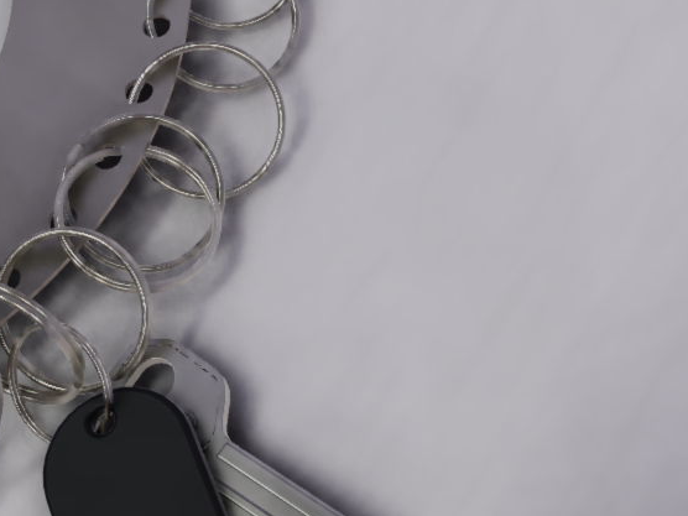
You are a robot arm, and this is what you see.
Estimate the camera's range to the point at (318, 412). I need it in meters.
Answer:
0.204 meters.
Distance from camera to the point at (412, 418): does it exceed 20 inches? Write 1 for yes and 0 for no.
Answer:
0
